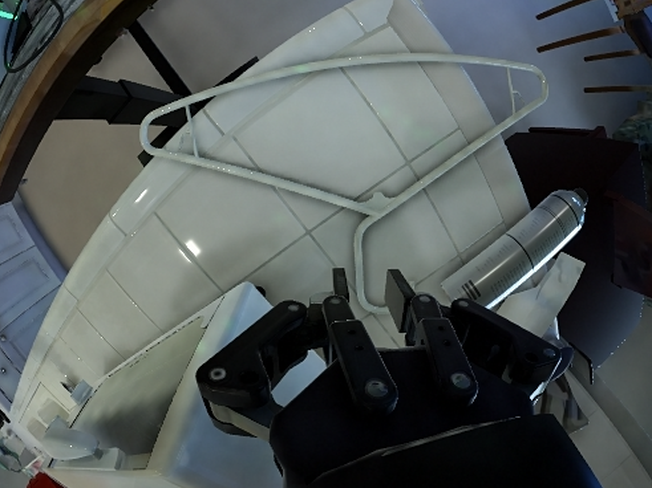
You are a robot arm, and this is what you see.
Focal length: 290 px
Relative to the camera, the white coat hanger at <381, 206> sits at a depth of 25 centimetres.
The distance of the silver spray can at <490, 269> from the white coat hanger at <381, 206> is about 12 centimetres.
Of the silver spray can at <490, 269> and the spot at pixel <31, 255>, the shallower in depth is the silver spray can at <490, 269>.
